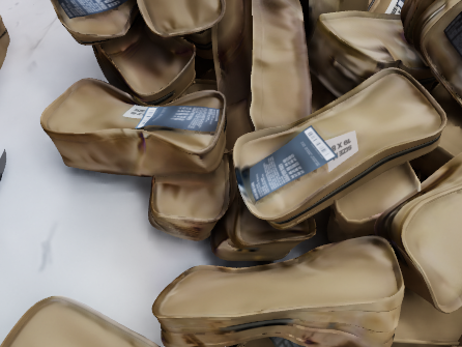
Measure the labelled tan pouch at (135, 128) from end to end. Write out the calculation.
Real span ≈ 19.2 cm
Edge pixels: (40, 119), (225, 138)
Apparent span = sqrt((225 - 40)^2 + (138 - 119)^2) = 186 px
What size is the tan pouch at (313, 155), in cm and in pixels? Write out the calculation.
Real span ≈ 19.0 cm
Edge pixels: (241, 195), (428, 93)
Apparent span = sqrt((428 - 241)^2 + (195 - 93)^2) = 213 px
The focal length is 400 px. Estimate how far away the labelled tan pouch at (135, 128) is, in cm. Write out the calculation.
Depth = focal length * real span / apparent span = 400 * 19.2 / 186 = 41.3 cm
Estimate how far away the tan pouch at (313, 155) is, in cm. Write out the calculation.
Depth = focal length * real span / apparent span = 400 * 19.0 / 213 = 35.7 cm
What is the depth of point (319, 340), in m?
0.285
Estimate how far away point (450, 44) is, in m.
0.376
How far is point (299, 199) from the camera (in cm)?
33.2
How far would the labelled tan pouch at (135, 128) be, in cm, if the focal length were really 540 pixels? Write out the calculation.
Depth = focal length * real span / apparent span = 540 * 19.2 / 186 = 55.7 cm
